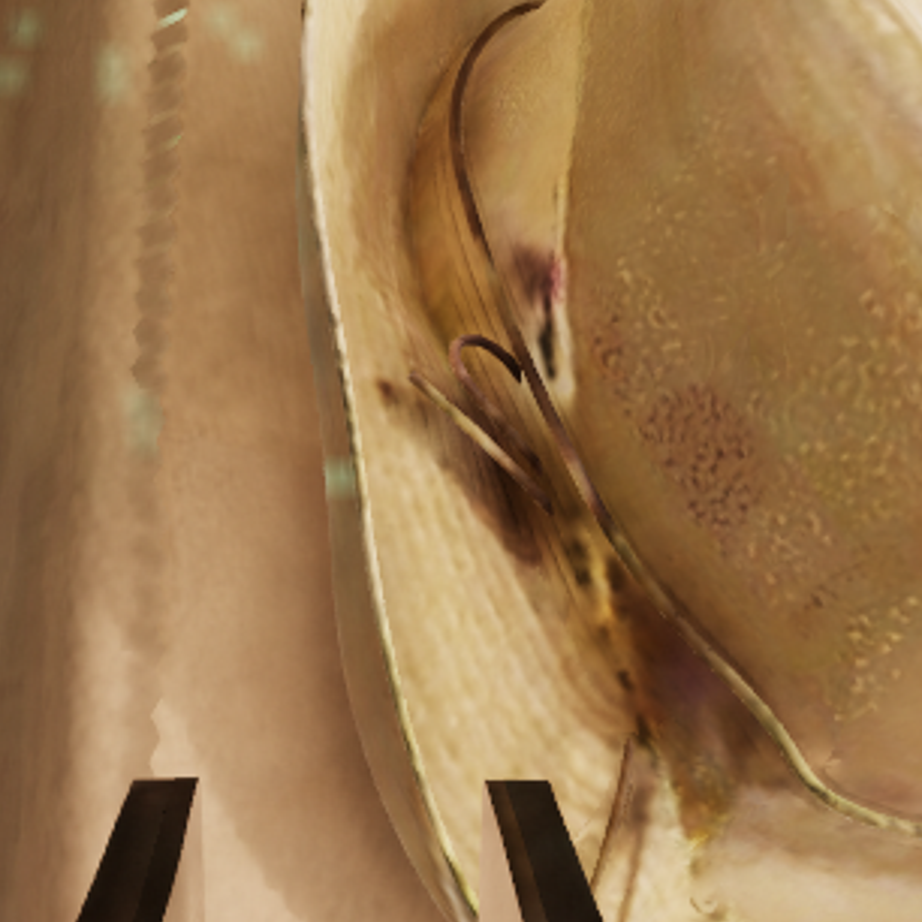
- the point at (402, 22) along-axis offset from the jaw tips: 16.3cm
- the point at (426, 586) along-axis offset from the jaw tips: 10.5cm
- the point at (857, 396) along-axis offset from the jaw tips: 7.5cm
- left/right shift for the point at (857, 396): right 8.0cm
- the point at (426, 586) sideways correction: right 1.6cm
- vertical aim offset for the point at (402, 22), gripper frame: up 10.1cm
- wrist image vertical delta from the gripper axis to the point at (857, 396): up 3.6cm
